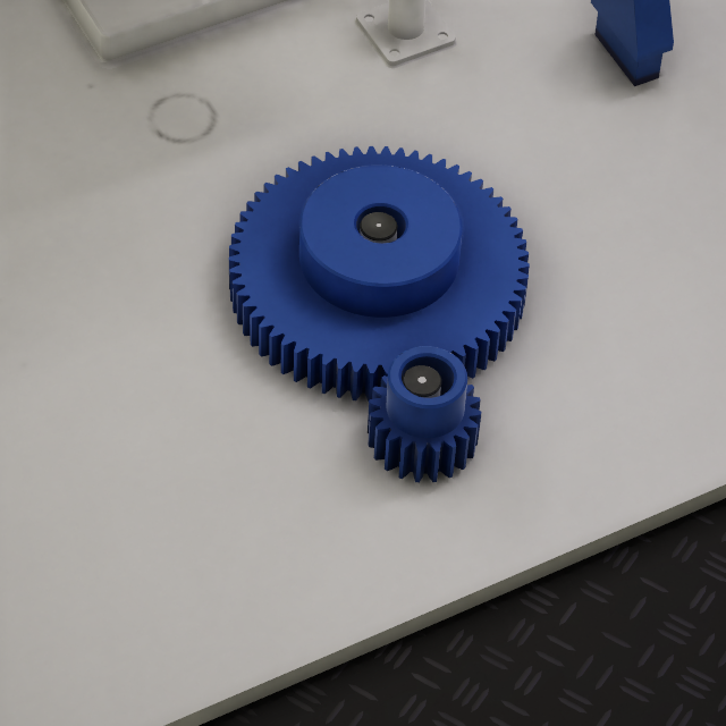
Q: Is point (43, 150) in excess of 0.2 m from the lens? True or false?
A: True.
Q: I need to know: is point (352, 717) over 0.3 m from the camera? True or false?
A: True.
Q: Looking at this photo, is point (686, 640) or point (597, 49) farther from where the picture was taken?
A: Point (597, 49).
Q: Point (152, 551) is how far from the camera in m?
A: About 0.502 m.
